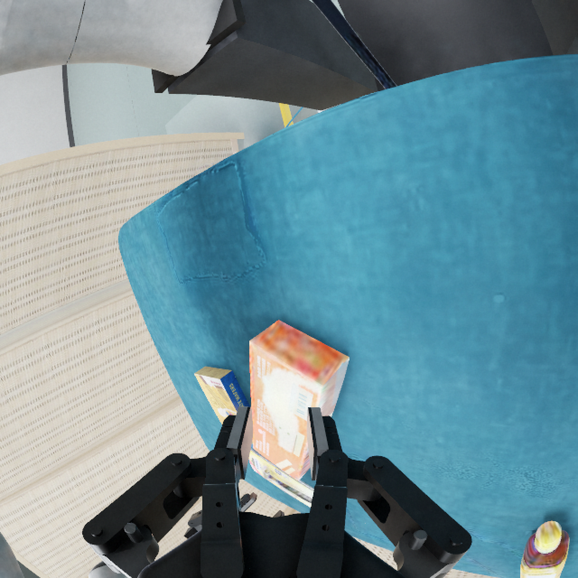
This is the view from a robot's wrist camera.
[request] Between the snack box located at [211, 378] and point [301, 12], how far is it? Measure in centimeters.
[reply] 57.3 cm
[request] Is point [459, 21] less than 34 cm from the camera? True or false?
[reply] False
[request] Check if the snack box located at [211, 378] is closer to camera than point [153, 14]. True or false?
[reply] False
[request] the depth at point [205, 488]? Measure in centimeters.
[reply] 8.6 cm
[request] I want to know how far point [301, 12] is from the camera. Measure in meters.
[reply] 0.284 m
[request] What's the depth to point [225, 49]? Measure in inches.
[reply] 9.1 in
